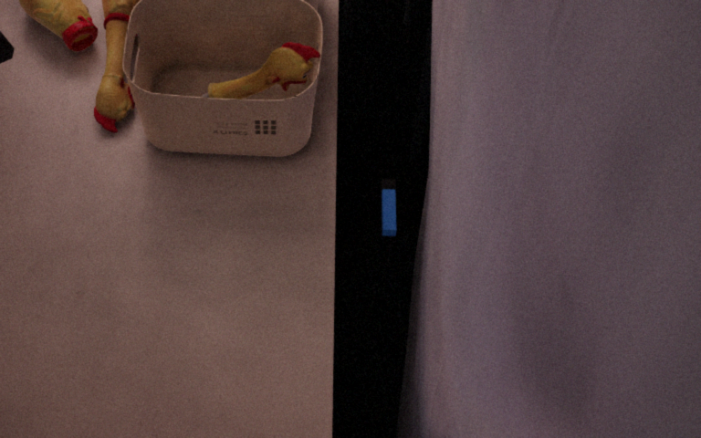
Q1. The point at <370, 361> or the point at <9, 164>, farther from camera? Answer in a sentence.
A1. Out of the point at <370, 361> and the point at <9, 164>, the one further from the camera is the point at <370, 361>.

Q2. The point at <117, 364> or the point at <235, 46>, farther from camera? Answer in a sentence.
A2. Out of the point at <117, 364> and the point at <235, 46>, the one further from the camera is the point at <235, 46>.

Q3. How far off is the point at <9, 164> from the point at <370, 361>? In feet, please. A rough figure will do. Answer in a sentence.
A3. The distance from the point at <370, 361> to the point at <9, 164> is 3 feet.

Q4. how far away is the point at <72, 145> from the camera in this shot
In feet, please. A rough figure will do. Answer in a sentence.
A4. Seen from the camera, the point at <72, 145> lies at a depth of 5 feet.

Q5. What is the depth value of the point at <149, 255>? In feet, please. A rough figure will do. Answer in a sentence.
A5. Along the camera's viewing axis, the point at <149, 255> is 4 feet out.

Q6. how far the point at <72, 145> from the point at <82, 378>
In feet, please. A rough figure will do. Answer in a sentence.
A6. The distance separating the point at <72, 145> and the point at <82, 378> is roughly 1 foot.

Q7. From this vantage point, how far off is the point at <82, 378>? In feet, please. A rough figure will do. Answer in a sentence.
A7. The distance between the lens and the point at <82, 378> is 4 feet.

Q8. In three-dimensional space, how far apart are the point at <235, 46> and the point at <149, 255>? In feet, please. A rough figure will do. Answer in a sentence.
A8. The 3D distance between the point at <235, 46> and the point at <149, 255> comes to 1 foot.

